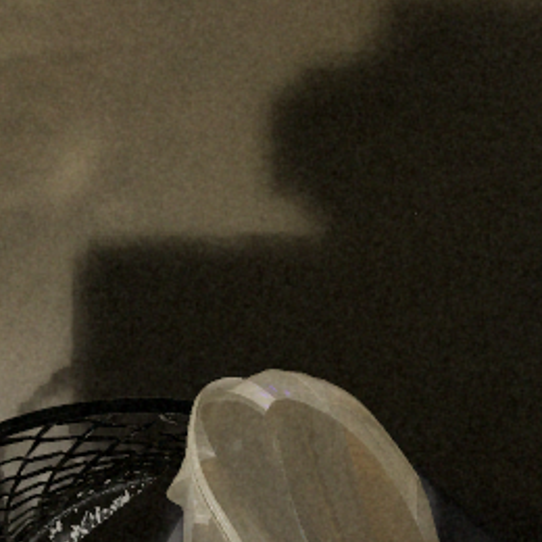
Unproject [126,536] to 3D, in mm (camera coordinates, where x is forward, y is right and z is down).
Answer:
(78, -16, 29)

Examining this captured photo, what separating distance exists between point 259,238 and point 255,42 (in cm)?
7.0

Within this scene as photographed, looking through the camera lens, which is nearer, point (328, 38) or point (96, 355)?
point (96, 355)

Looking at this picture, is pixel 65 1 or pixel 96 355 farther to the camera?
pixel 65 1

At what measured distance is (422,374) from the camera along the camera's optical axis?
0.26 meters

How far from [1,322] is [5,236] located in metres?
0.03

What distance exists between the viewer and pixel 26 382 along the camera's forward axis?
24.7cm

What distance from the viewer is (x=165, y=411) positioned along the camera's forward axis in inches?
5.79

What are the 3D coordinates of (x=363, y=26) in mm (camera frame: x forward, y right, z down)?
(275, 32, -85)

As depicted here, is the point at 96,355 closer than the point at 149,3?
Yes

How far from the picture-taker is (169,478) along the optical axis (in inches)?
3.89

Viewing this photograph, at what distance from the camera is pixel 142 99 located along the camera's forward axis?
26.6 cm

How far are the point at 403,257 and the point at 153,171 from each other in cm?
9.1

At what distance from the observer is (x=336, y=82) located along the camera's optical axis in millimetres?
271

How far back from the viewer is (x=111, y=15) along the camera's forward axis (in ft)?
0.89

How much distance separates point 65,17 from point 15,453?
0.15 meters

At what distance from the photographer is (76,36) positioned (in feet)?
0.88
